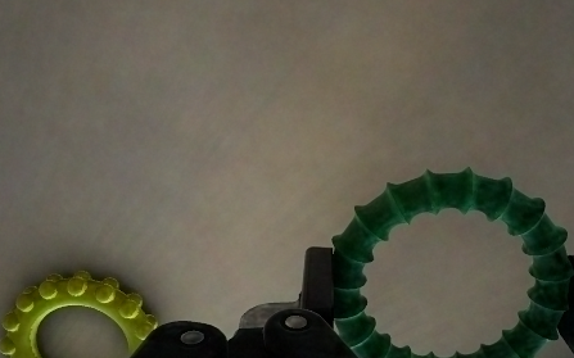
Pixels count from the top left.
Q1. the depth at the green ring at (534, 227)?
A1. 5.9 in

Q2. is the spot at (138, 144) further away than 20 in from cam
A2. no

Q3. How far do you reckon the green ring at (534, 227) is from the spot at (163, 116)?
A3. 6.2 in

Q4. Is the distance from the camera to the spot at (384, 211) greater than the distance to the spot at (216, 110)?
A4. no

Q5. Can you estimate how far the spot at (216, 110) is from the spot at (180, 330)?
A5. 5.9 in

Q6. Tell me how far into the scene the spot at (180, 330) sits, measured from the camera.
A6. 4.6 in

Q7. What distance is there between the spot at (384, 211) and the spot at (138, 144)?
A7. 5.5 in

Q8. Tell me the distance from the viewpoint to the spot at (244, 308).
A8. 11.1 in

